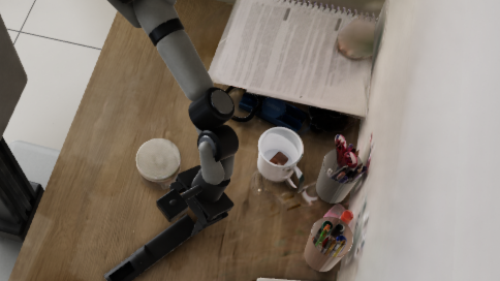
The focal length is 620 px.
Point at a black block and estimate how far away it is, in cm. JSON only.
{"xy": [134, 260], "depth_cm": 118.0}
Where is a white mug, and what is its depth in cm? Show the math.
Location: (278, 137)
Opposite edges: (280, 127), (280, 181)
Size in pixels = 181 - 127 = 54 px
Physical size ≈ 11.1 cm
Distance from the camera = focal length * physical size / size in pixels = 620 * 11.1 / 54 = 127.4 cm
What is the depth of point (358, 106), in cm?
125.4
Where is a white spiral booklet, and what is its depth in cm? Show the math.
Location: (258, 58)
Opposite edges: (228, 34), (371, 67)
Size in pixels = sqrt((371 - 228)^2 + (67 - 34)^2) = 147 px
Physical size ≈ 30.7 cm
Distance from the camera = focal length * physical size / size in pixels = 620 * 30.7 / 147 = 129.5 cm
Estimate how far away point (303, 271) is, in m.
1.17
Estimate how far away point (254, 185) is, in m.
1.26
